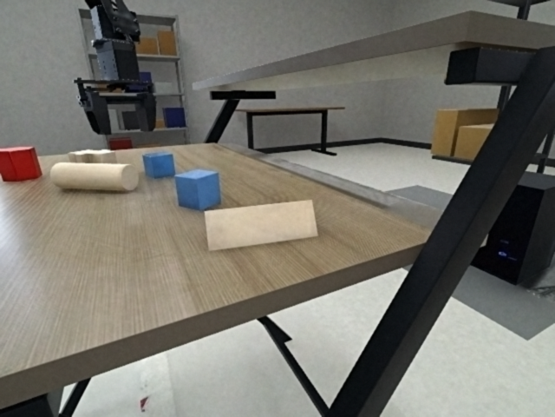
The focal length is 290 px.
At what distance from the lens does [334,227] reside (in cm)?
23.3

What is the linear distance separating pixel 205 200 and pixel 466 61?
22.5 centimetres

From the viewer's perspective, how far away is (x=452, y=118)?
1.537 meters

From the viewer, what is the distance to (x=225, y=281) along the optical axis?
165 millimetres

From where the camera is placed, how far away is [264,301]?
0.155m

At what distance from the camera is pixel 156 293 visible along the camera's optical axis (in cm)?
15.6

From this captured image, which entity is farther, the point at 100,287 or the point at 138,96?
the point at 138,96

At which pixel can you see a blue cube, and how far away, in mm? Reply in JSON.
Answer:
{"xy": [154, 164], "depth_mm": 389}

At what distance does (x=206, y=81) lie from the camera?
58.7 cm

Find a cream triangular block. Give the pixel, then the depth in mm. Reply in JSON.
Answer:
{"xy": [234, 228], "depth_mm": 204}

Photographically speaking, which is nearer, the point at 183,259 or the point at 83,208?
the point at 183,259

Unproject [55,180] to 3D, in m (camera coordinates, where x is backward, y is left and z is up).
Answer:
(-0.343, 0.261, 0.033)

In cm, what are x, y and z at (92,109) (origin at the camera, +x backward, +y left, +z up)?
(-35.8, 22.7, 12.0)

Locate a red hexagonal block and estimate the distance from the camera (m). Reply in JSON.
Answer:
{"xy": [19, 166], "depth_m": 0.390}

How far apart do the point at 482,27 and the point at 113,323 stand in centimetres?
25.2

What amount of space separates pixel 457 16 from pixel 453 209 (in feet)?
0.379

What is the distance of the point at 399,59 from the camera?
9.23 inches

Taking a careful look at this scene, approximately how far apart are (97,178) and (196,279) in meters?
0.238

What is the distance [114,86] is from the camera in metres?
0.375
